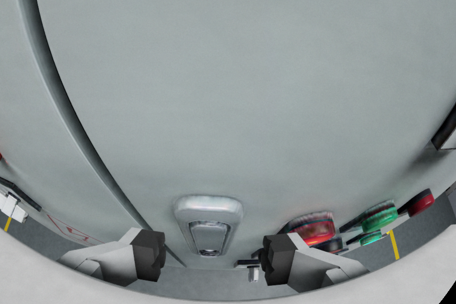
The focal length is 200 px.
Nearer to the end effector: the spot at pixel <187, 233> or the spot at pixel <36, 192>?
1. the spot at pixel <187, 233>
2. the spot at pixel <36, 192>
1.
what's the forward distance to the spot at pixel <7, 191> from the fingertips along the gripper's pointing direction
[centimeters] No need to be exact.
4 centimetres
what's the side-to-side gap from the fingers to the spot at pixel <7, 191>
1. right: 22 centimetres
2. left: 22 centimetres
2.
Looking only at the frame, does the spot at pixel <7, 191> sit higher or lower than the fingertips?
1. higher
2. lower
1.
